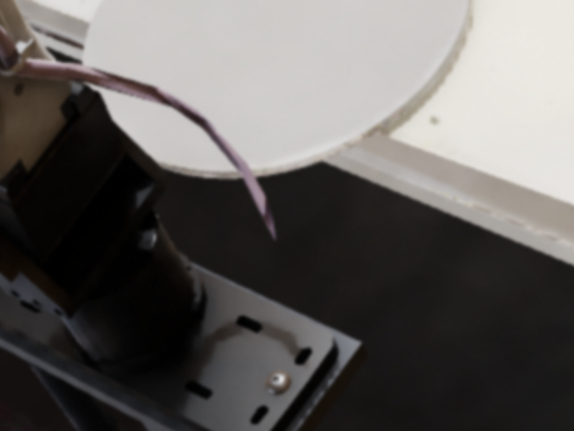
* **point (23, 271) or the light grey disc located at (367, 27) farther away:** The light grey disc located at (367, 27)
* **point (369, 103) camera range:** 98.1 cm
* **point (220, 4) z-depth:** 105.9 cm
